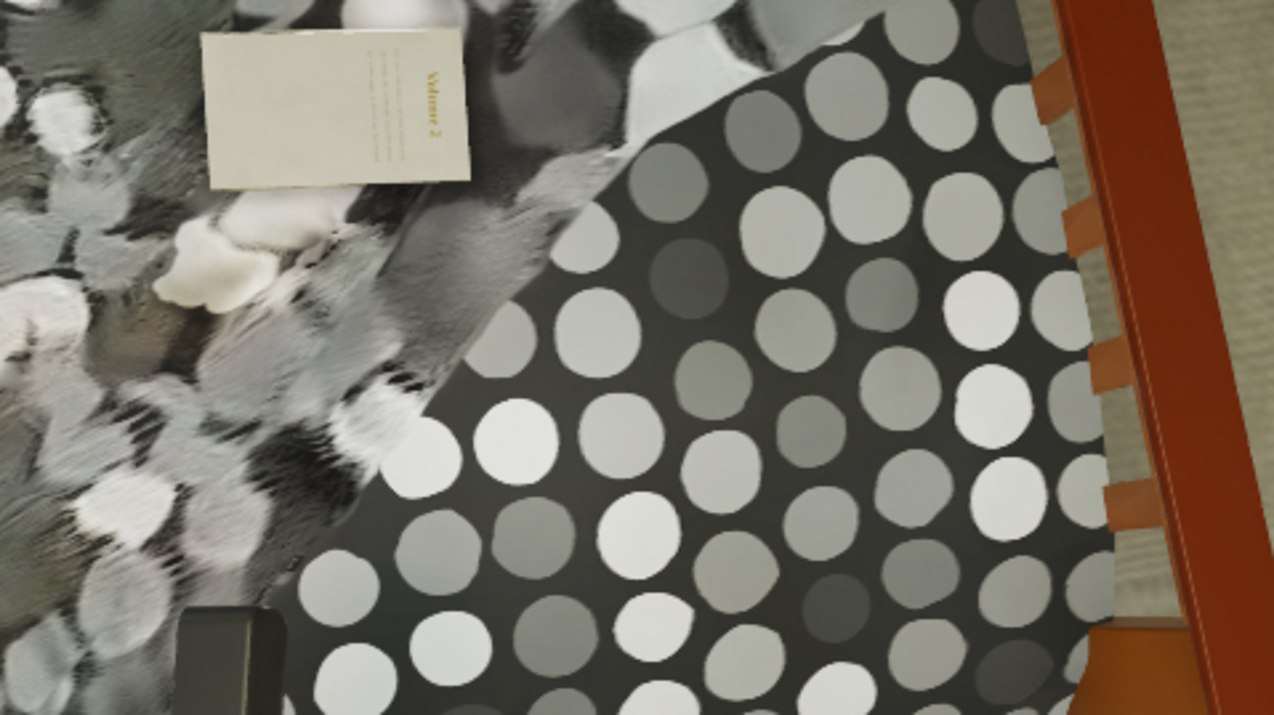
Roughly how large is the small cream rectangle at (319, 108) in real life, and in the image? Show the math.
Actual size ~ 17.3 cm
Edge pixels: (205, 112), (465, 105)
Size in the image = sqrt((465 - 205)**2 + (112 - 105)**2) = 260 px
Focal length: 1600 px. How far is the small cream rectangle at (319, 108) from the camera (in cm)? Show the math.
Depth = focal length * actual size / size in the image = 1600 * 17.3 / 260 = 106.5 cm
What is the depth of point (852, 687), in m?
1.178
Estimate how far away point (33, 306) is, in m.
1.053
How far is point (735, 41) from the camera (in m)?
1.124
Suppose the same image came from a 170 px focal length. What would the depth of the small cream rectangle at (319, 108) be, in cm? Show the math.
Depth = focal length * actual size / size in the image = 170 * 17.3 / 260 = 11.3 cm
